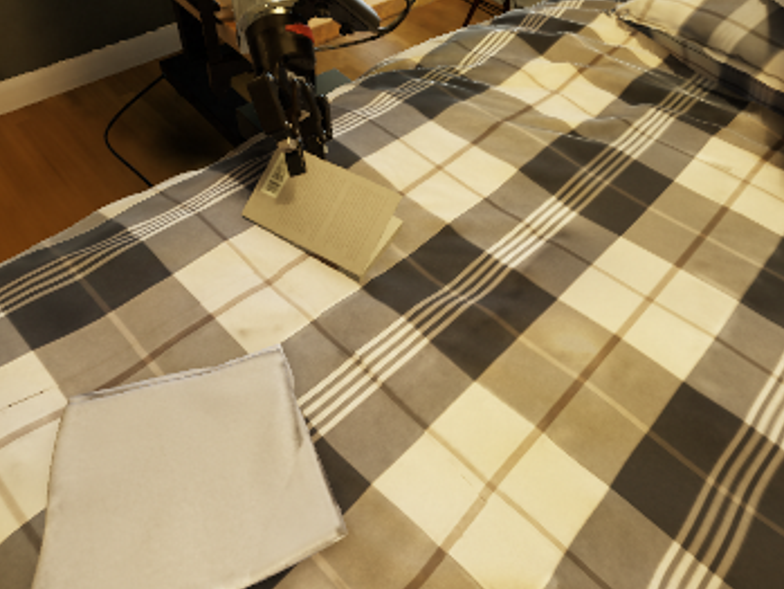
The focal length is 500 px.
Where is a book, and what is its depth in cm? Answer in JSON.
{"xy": [358, 219], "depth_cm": 58.2}
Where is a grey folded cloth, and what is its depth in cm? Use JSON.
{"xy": [243, 464], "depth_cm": 43.0}
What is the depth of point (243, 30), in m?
0.58
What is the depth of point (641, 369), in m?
0.53
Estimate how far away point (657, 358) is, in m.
0.54
